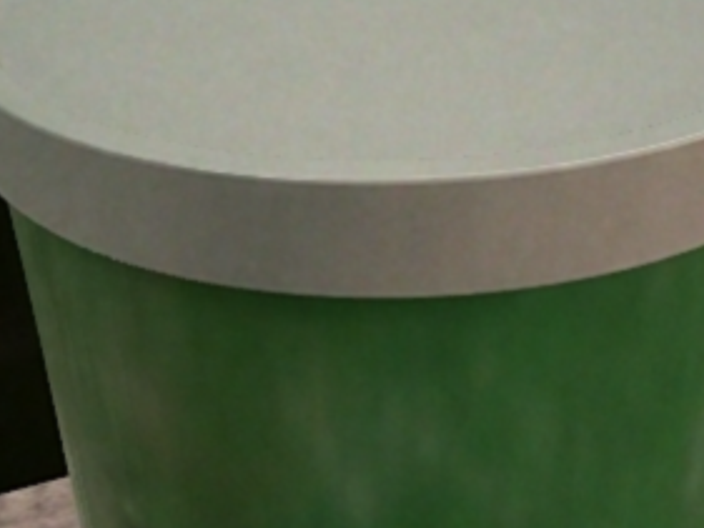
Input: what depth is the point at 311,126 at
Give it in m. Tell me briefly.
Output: About 0.081 m.
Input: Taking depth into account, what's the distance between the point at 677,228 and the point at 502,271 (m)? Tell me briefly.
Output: Around 0.011 m, point to point.
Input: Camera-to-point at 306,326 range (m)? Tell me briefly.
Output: Its depth is about 0.081 m.
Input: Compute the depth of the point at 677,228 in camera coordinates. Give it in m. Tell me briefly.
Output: Roughly 0.078 m from the viewpoint.
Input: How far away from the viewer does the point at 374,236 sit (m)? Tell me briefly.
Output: 0.075 m from the camera.
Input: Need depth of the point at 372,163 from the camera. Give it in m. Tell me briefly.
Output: Close to 0.074 m.
